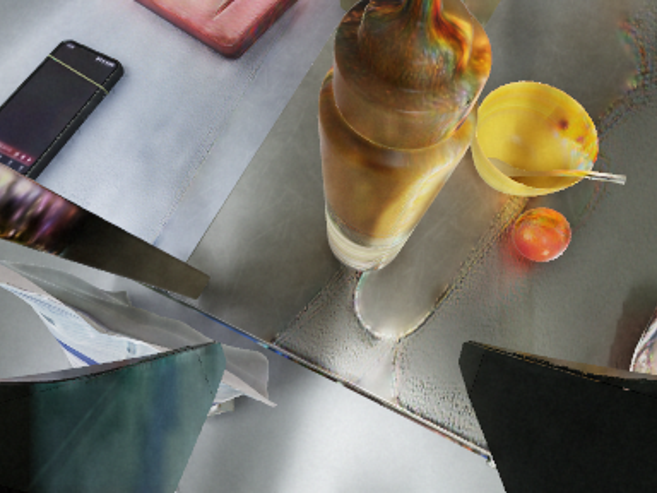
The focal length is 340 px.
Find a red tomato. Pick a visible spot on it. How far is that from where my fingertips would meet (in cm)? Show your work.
Where the fingertips would meet: at (341, 337), depth ≈ 12.0 cm
Red tomato: at (539, 243), depth ≈ 29.9 cm
Ahead = object depth − fingertip depth = 29.9 − 12.0 = 17.9 cm
Right of the fingertips ≈ 16.9 cm
Down from the fingertips ≈ -3.4 cm
Straight-line distance = √(ahead² + right² + down²) = √(17.9² + 16.9² + (-3.4)²) = 24.9 cm
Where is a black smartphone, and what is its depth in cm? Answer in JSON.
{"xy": [21, 134], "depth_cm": 35.2}
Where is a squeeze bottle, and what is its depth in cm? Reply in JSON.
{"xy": [373, 199], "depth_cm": 16.1}
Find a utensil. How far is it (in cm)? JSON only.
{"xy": [618, 178], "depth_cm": 28.0}
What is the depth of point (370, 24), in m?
0.11
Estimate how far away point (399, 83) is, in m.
0.11
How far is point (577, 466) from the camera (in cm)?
6.4
